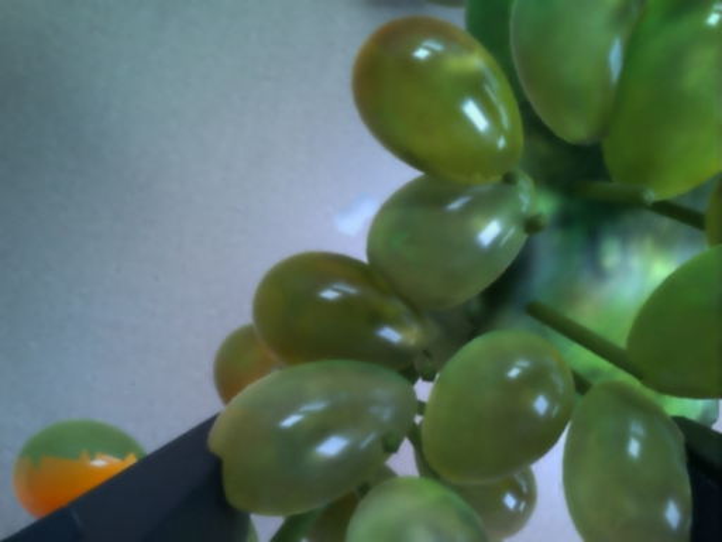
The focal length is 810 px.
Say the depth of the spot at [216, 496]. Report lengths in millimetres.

86

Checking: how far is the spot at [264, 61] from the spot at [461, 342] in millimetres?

181

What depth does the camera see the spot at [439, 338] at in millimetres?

117

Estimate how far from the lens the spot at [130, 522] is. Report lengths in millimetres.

71

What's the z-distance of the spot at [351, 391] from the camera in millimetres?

90

